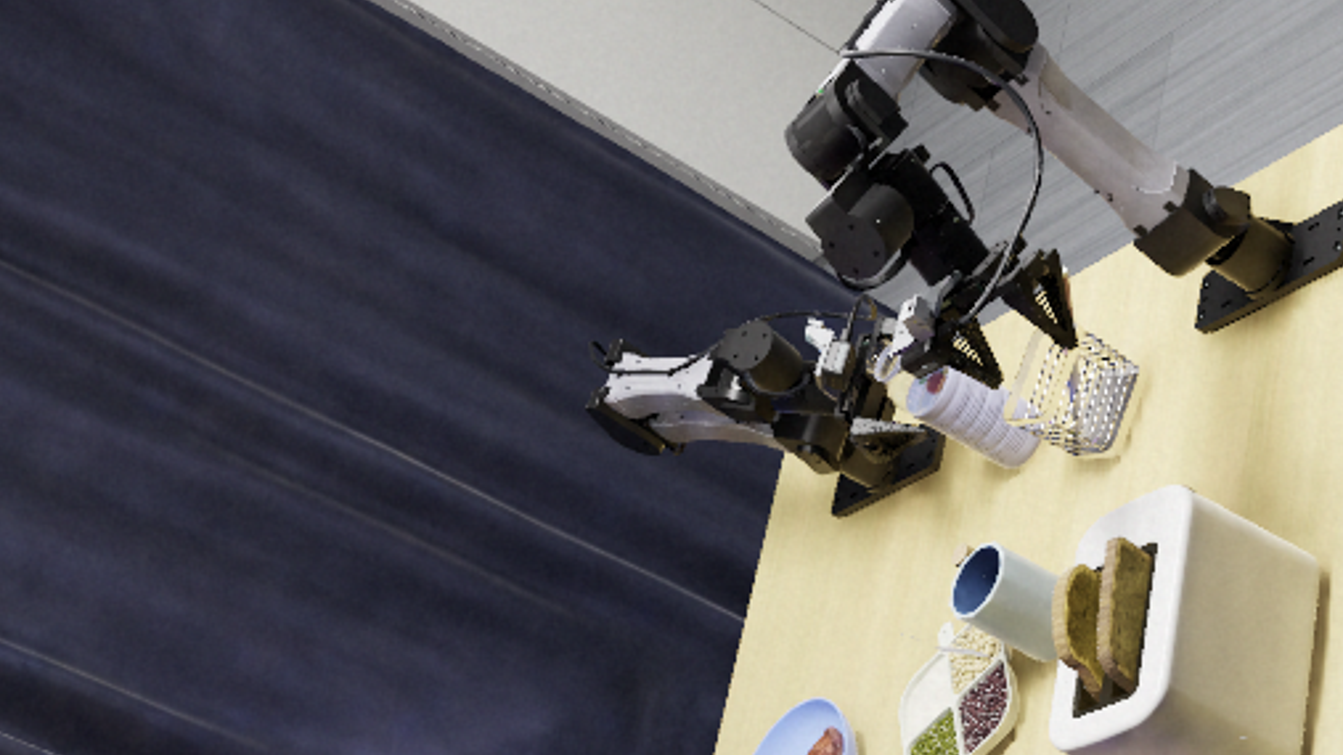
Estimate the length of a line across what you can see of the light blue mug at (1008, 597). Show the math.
True size ≈ 8.2 cm
Opposite edges: (989, 635), (1029, 559)
Apparent size = √((1029 − 989)² + (635 − 559)²) = 86 px
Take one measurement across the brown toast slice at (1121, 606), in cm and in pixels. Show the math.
True size ≈ 12.1 cm
Opposite edges: (1113, 680), (1129, 541)
Apparent size = √((1129 − 1113)² + (680 − 541)²) = 140 px
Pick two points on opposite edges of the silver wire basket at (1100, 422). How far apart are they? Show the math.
True size ≈ 11.4 cm
Opposite edges: (1050, 444), (1101, 342)
Apparent size = √((1101 − 1050)² + (444 − 342)²) = 114 px
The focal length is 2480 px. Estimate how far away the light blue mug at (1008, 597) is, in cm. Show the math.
Distance = focal length × true size / apparent size = 2480 × 8.2 / 86 = 236.5 cm
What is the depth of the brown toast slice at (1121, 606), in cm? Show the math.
Distance = focal length × true size / apparent size = 2480 × 12.1 / 140 = 214.3 cm
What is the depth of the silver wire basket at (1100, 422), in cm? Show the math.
Distance = focal length × true size / apparent size = 2480 × 11.4 / 114 = 248.0 cm
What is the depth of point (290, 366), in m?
3.341
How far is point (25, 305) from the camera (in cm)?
311.4
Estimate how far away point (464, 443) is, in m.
3.468
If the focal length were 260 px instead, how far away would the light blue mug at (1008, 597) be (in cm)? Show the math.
Distance = focal length × true size / apparent size = 260 × 8.2 / 86 = 24.8 cm
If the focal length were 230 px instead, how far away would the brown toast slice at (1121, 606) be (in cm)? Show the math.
Distance = focal length × true size / apparent size = 230 × 12.1 / 140 = 19.9 cm
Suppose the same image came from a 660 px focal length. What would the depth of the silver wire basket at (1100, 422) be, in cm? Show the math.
Distance = focal length × true size / apparent size = 660 × 11.4 / 114 = 66.0 cm
